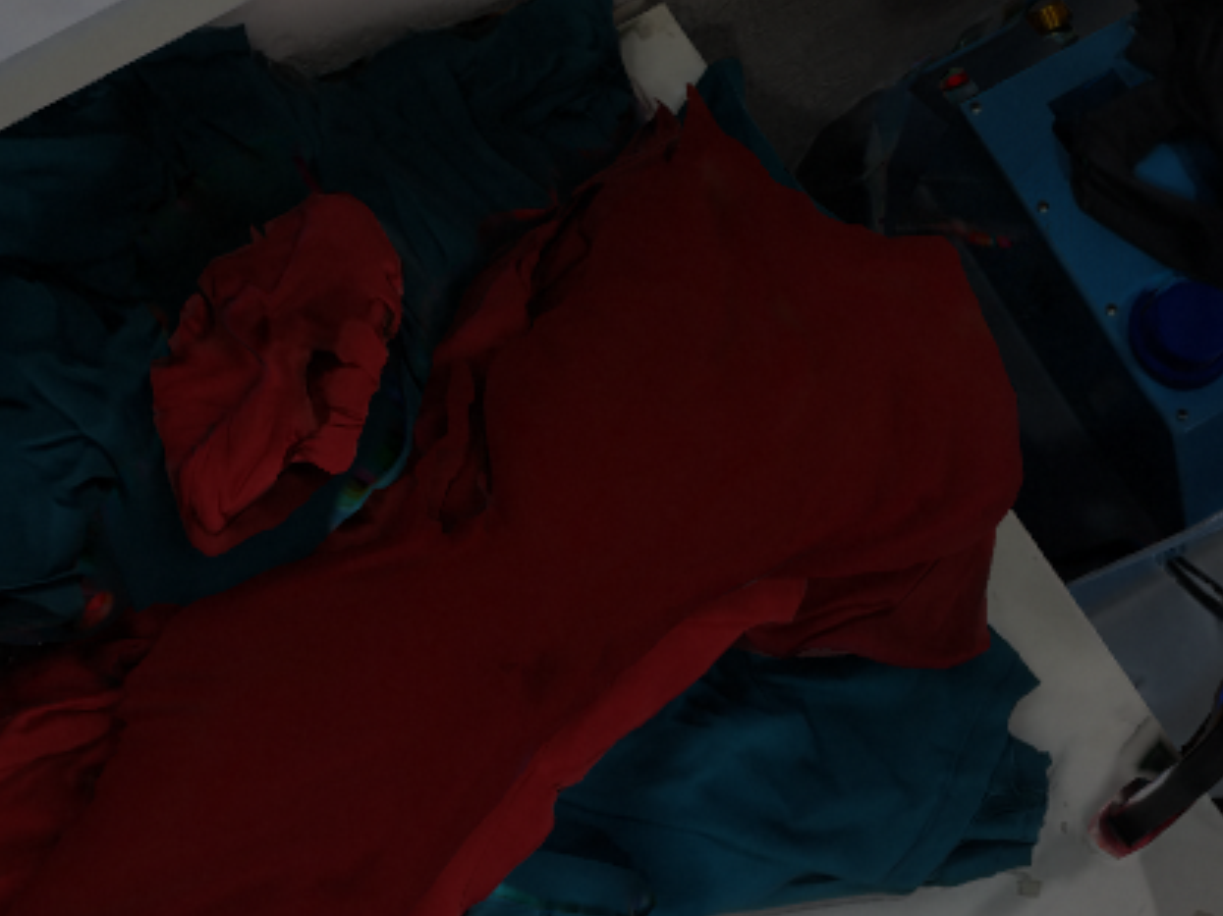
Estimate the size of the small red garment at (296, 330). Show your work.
True size ≈ 16.5 cm
Edges: (185, 532), (365, 206)
Size in the image = √((365 - 185)² + (532 - 206)²) = 372 px
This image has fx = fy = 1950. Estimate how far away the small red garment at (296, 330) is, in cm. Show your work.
Depth = focal length × true size / size in the image = 1950 × 16.5 / 372 = 86.5 cm
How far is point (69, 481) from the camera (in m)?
0.84
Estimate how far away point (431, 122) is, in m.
1.03
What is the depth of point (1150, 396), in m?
1.36
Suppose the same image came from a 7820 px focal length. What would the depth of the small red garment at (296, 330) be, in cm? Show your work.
Depth = focal length × true size / size in the image = 7820 × 16.5 / 372 = 346.9 cm
